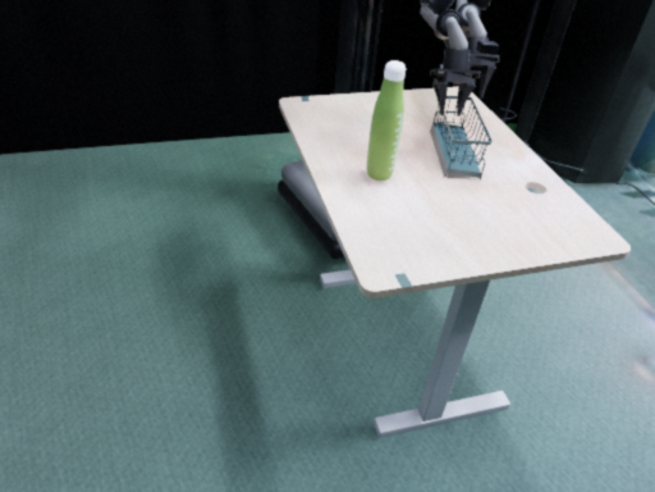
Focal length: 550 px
further back: the dark gray wire basket @ <459, 154> or the surface at <297, 331>: The surface at <297, 331>.
d(the green bottle @ <378, 165>, the dark gray wire basket @ <459, 154>): 0.25 meters.
camera range to the green bottle @ <378, 165>: 1.25 meters.
3D distance between the surface at <210, 23> and the surface at <640, 1>: 1.73 meters.
the surface at <305, 456> distance to camera: 1.49 meters.
further back: the surface at <549, 411> or the surface at <477, 285>: The surface at <549, 411>.
farther from camera (the surface at <640, 1> vs the surface at <393, 101>): The surface at <640, 1>.
estimated depth of the surface at <210, 23>: 2.39 meters.
